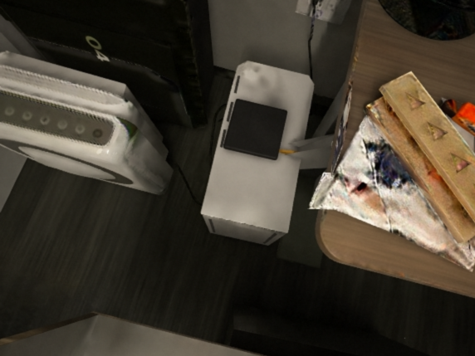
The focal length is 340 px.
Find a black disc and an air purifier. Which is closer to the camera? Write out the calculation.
Black disc: pixel (411, 10), depth ≈ 53.1 cm
Air purifier: pixel (32, 110), depth ≈ 72.1 cm
Depths: 53.1 < 72.1
Closer: black disc
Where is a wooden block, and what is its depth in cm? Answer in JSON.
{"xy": [474, 186], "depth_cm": 41.8}
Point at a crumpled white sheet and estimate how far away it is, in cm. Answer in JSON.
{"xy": [384, 195], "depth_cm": 44.5}
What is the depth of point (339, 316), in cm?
113.7
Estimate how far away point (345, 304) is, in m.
1.149
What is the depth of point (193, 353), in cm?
58.1
